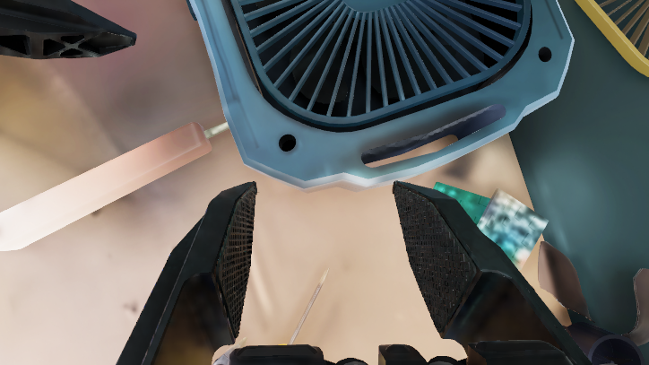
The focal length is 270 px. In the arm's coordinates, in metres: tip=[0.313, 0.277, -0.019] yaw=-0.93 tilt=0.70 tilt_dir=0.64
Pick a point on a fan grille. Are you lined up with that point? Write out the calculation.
Fan grille: at (631, 58)
Where the gripper would land, going straight down: (312, 199)
Offset right in the image ≈ 0.234 m
Offset up in the image ≈ 0.103 m
Image right, in the arm's axes = (cos(yaw), sin(yaw)) = (cos(-0.93), sin(-0.93)) = (0.598, -0.802)
Image up, in the arm's axes = (-sin(yaw), cos(yaw)) = (0.802, 0.598)
Move = offset right × image right + offset up × image up = 0.234 × (0.598, -0.802) + 0.103 × (0.802, 0.598) = (0.223, -0.126) m
Goal = tip + move = (0.313, 0.277) + (0.223, -0.126) = (0.536, 0.151) m
Distance to move = √(0.223² + (-0.126)²) = 0.256 m
Lined up (within 0.02 m)? 0.256 ≥ 0.02, so no
